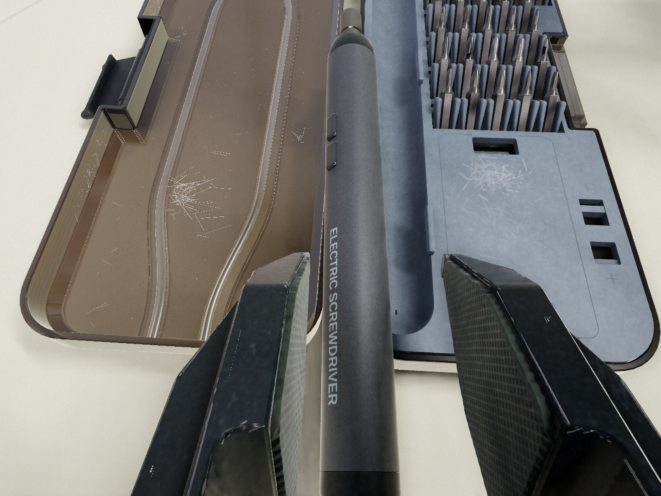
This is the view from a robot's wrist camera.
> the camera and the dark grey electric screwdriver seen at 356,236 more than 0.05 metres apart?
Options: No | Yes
Yes
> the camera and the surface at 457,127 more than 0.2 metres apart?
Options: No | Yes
No
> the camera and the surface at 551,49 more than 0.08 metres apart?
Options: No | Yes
Yes
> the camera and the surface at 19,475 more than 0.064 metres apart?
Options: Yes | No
Yes
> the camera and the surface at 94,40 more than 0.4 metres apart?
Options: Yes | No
No
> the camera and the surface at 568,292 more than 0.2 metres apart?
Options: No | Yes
No
